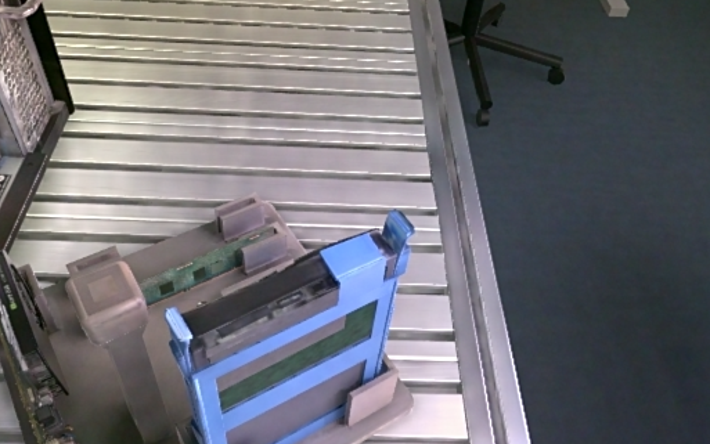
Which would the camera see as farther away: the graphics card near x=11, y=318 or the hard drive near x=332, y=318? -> graphics card
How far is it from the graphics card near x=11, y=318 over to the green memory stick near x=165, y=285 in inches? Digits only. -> 4.3
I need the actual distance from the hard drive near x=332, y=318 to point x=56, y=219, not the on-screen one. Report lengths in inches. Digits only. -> 12.1
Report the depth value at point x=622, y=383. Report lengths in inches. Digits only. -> 54.8
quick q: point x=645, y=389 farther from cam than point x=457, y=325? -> yes
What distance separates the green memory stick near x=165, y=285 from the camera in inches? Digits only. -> 17.3
